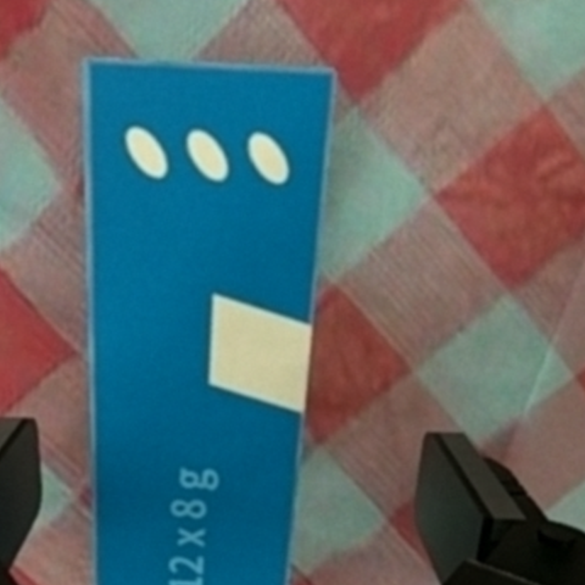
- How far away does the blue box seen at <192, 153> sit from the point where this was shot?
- 123 millimetres
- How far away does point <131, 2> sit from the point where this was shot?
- 174 millimetres
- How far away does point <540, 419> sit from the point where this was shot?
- 203 millimetres
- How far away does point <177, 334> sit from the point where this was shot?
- 128 millimetres
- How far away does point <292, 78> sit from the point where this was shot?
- 122 millimetres
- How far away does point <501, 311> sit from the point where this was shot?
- 196 millimetres
